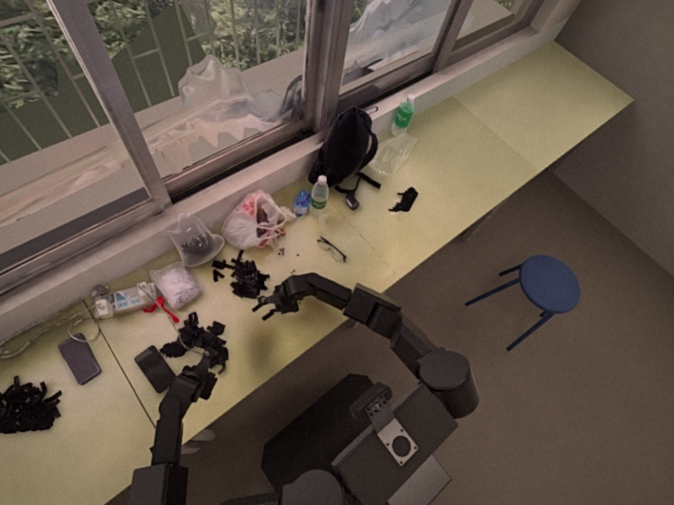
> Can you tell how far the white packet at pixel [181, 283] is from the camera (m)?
1.35 m
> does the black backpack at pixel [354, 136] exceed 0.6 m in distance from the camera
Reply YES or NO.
YES
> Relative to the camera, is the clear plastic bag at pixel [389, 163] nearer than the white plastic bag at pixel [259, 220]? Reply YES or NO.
NO
